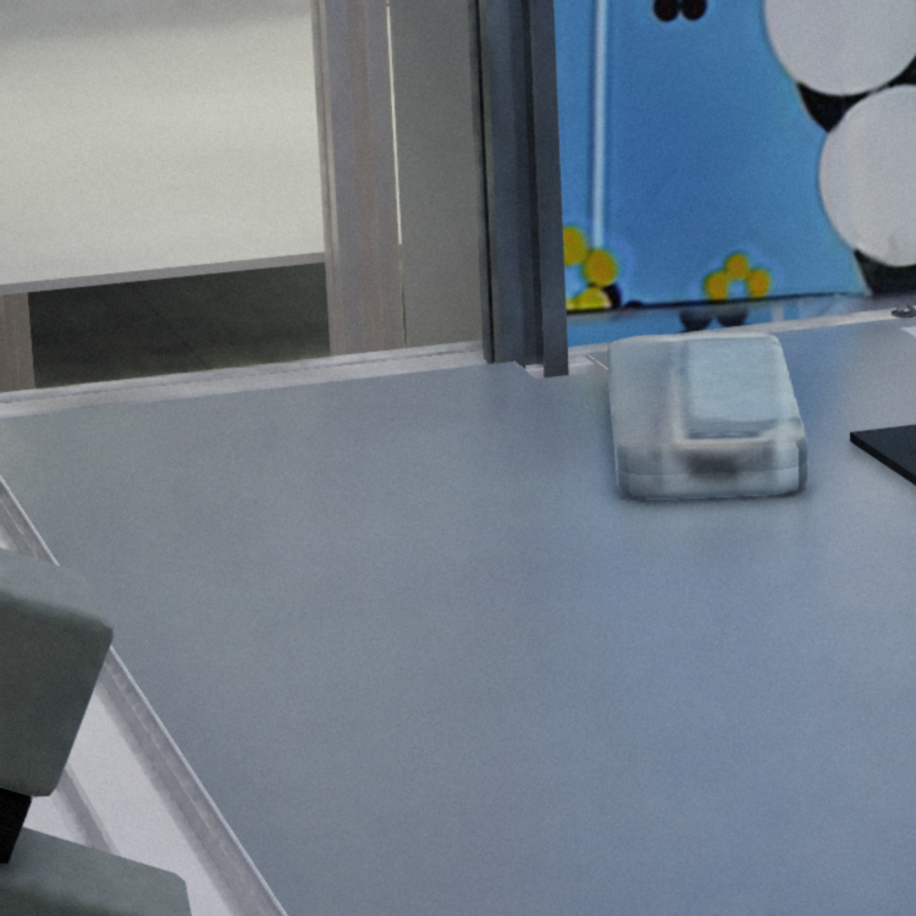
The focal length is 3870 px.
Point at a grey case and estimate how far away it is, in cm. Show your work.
Location: (691, 388)
Endpoints: (611, 419), (798, 411)
Size in the image = sqrt((798 - 611)^2 + (419 - 411)^2) = 187 px
True size: about 7.0 cm
Distance = focal length * true size / size in the image = 3870 * 7.0 / 187 = 144.9 cm
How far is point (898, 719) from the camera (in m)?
1.17
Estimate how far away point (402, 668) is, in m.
1.23
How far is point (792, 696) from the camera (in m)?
1.19
